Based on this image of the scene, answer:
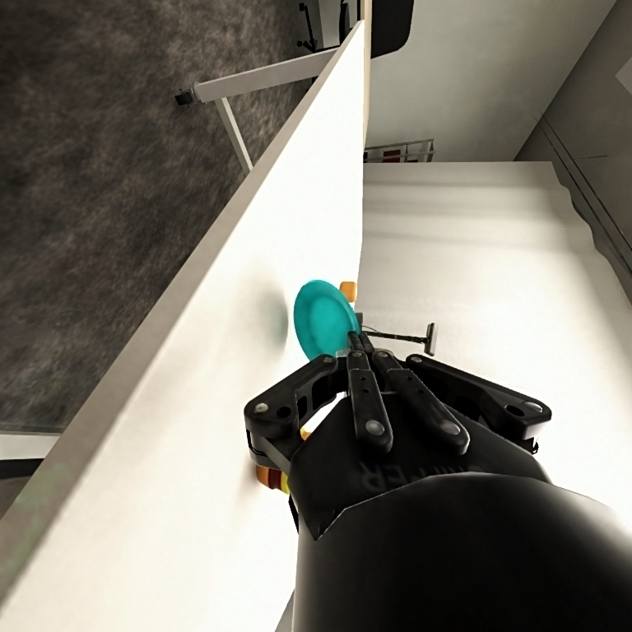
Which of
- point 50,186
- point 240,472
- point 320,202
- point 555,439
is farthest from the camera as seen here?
point 555,439

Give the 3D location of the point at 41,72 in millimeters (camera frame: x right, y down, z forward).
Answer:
(-738, -654, 549)

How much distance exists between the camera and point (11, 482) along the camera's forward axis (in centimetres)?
54.7

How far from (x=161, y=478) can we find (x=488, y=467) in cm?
13.4

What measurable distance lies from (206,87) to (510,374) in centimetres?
243.0

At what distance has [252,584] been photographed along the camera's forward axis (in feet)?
0.634

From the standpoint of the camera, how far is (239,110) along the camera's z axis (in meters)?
1.316

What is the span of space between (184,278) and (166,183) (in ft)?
3.676

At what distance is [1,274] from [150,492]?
33.38 inches

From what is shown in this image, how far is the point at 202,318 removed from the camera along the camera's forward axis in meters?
0.113

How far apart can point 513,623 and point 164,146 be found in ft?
4.352

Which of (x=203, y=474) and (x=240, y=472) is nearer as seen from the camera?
(x=203, y=474)

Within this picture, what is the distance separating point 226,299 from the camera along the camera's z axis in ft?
0.430

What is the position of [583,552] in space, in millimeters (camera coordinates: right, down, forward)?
(36, 32, 27)

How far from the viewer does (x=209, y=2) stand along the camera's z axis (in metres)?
1.040

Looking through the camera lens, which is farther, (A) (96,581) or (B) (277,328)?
(B) (277,328)

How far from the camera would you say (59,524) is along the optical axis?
64 millimetres

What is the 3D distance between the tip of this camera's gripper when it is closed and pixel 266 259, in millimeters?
104

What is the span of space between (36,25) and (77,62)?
0.258 feet

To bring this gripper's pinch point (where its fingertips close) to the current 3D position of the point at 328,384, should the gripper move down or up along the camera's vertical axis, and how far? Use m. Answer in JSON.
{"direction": "down", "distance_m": 0.018}

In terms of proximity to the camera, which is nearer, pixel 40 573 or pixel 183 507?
pixel 40 573

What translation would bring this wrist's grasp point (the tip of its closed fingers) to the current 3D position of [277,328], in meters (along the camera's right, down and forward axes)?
(-0.072, -0.008, 0.037)

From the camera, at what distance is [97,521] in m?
0.073

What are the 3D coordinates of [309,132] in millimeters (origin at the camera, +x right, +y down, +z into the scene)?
(-8, -234, 260)

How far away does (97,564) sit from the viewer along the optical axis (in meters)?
0.074

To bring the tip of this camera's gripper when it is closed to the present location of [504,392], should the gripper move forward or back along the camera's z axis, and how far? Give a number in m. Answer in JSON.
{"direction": "back", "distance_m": 0.080}

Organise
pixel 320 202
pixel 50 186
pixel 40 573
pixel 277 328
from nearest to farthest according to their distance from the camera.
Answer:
pixel 40 573, pixel 277 328, pixel 320 202, pixel 50 186
